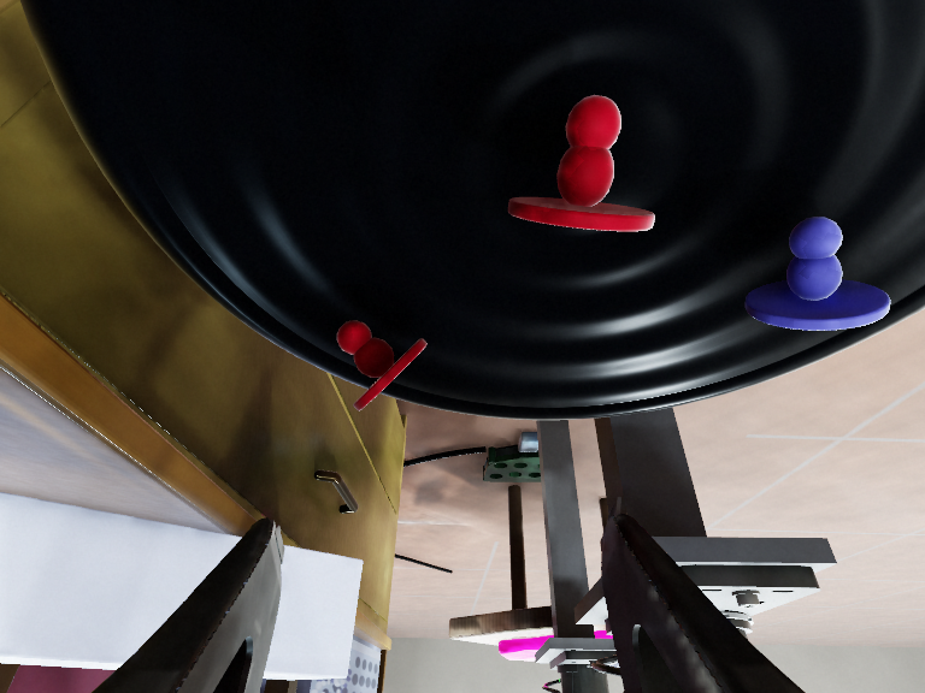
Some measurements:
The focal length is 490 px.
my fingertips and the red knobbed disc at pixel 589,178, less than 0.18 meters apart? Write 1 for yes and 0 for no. 1
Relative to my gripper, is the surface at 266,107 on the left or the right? Left
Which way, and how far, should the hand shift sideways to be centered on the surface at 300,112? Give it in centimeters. 4 centimeters left
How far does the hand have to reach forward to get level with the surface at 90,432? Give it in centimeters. 6 centimeters
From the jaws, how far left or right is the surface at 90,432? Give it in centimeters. 12 centimeters left
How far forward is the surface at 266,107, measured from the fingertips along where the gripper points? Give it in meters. 0.10 meters
